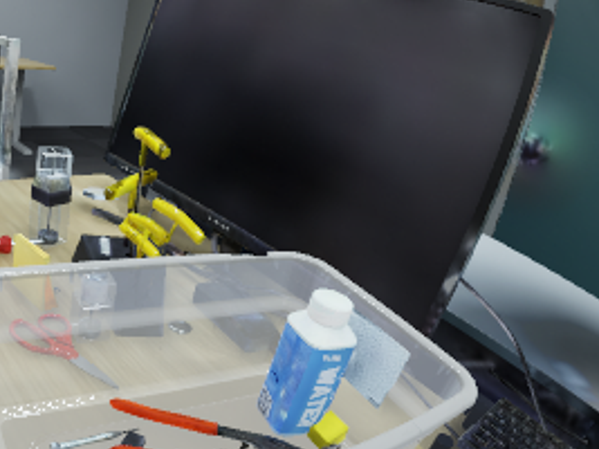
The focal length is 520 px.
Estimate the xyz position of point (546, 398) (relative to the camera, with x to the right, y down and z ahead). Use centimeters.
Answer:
(47.8, 29.4, 86.4)

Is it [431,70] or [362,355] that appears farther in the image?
[431,70]

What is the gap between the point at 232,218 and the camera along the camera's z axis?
2.517ft

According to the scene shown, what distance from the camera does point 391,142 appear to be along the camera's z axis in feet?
2.066

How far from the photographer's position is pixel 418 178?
60.5cm

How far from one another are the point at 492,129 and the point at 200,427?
0.439 m

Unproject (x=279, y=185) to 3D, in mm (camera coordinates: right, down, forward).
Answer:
(-27, -54, 723)

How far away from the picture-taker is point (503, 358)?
35.04 inches

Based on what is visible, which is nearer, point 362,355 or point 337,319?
point 337,319

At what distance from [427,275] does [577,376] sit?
531mm

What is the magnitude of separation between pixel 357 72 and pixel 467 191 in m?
0.214

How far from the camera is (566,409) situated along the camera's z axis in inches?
32.95

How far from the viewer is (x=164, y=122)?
884 mm

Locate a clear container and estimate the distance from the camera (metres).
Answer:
[10,378], 0.389 metres

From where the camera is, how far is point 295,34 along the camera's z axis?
73.2 cm

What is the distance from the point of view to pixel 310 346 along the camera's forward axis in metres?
0.453

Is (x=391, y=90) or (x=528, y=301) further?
(x=528, y=301)

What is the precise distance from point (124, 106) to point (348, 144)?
0.515 metres
